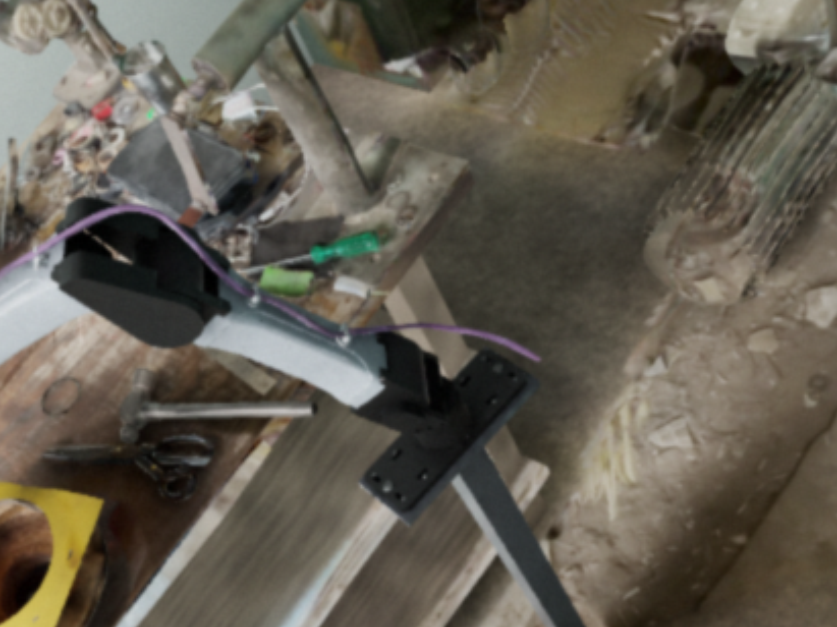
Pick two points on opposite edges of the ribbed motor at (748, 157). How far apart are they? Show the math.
Physical size ~ 25.7 cm
Edges: (708, 130), (814, 201)
Size in the image = sqrt((814 - 708)**2 + (201 - 130)**2) = 128 px
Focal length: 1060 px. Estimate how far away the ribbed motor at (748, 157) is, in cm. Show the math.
Distance = focal length * physical size / size in the image = 1060 * 25.7 / 128 = 212.8 cm
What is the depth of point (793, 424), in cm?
205.3
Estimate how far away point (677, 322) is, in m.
2.251
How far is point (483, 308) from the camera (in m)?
2.460
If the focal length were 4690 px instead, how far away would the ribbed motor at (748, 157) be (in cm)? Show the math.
Distance = focal length * physical size / size in the image = 4690 * 25.7 / 128 = 941.7 cm
